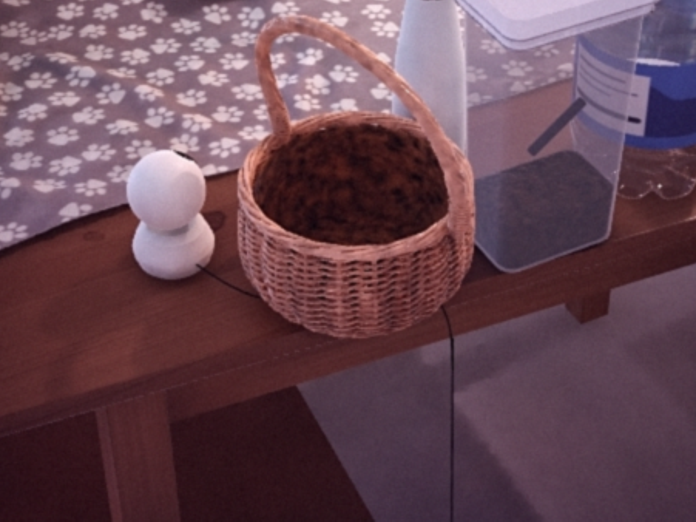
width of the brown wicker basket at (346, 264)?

0.20 m.

